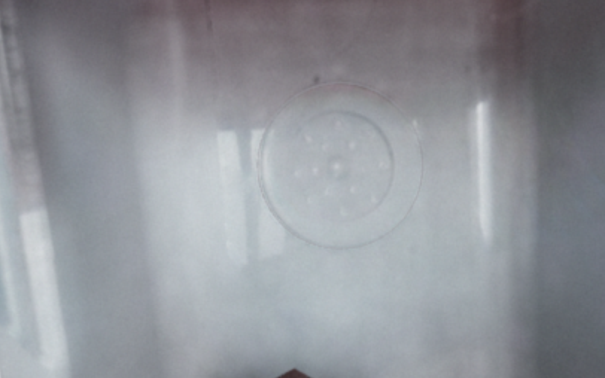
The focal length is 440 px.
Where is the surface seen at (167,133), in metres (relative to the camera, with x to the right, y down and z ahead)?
(-0.049, -0.020, 0.168)

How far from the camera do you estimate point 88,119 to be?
5.30 inches

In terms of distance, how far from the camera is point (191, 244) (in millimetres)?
173

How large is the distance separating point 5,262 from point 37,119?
0.036 metres

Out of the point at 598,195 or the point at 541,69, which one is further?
the point at 541,69

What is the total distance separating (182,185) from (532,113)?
130 mm

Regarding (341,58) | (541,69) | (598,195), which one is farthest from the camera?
(341,58)

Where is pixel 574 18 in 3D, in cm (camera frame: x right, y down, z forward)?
(8.0, -5.0, 12.6)

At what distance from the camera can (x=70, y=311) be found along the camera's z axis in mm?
120

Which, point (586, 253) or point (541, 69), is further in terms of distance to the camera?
point (541, 69)

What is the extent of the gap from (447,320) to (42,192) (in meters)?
0.143

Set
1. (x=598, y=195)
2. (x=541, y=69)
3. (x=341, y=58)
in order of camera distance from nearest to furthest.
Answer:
(x=598, y=195), (x=541, y=69), (x=341, y=58)

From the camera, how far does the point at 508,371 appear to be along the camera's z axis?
16.4 cm

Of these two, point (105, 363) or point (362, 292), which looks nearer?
point (105, 363)

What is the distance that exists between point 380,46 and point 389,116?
2.6cm

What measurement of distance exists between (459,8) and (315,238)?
10.1 centimetres

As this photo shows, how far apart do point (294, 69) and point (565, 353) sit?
13.7 cm

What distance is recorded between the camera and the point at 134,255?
152 millimetres

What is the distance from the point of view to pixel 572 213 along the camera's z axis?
5.07 inches

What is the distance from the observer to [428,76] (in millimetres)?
163

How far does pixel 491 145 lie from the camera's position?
0.161 meters

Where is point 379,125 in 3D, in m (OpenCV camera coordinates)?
(0.029, -0.024, 0.165)

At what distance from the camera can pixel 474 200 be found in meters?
0.164
